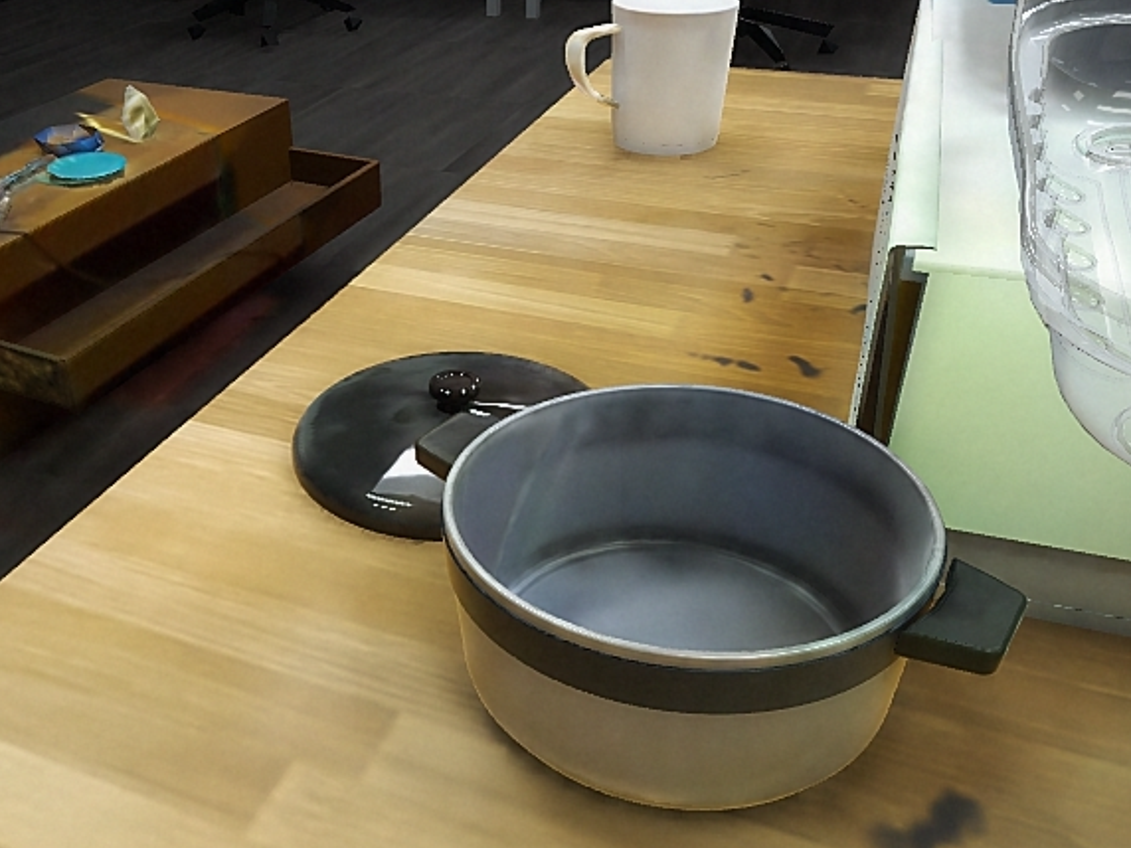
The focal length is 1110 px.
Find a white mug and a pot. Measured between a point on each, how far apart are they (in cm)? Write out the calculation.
White mug: pixel (675, 66), depth ≈ 64.3 cm
Pot: pixel (619, 619), depth ≈ 33.4 cm
Offset across the image ≈ 29.1 cm
Depth offset = 64.3 − 33.4 = 30.9 cm
Straight-line distance = √(offset across the image² + depth offset²) = √(29.1² + 30.9²) = 42.4 cm
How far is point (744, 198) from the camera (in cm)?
61.4
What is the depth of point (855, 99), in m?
0.751
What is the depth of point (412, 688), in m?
0.318
